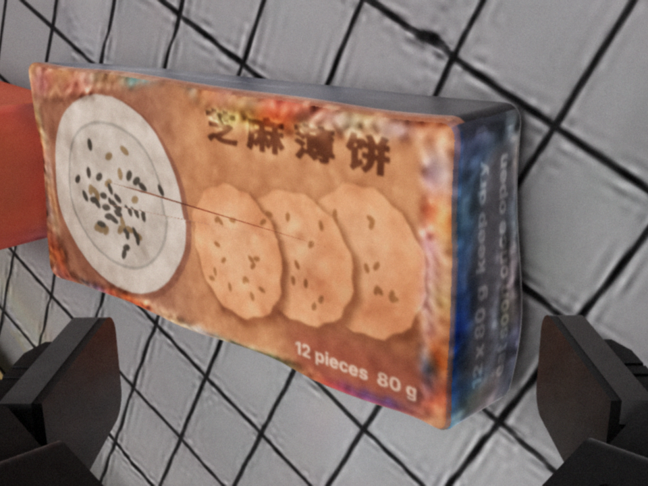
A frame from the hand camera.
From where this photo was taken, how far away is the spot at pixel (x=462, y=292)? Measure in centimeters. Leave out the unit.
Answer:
20.3
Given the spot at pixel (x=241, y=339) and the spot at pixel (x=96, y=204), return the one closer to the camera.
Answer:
spot at pixel (x=241, y=339)
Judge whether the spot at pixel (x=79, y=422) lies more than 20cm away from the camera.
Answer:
no
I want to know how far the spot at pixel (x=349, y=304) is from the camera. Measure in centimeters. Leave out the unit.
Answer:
22.2
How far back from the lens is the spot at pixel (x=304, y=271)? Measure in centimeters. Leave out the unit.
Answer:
23.1
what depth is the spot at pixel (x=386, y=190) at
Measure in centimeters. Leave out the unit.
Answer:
20.3
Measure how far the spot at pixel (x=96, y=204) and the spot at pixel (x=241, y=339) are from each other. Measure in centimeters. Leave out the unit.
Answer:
8.9
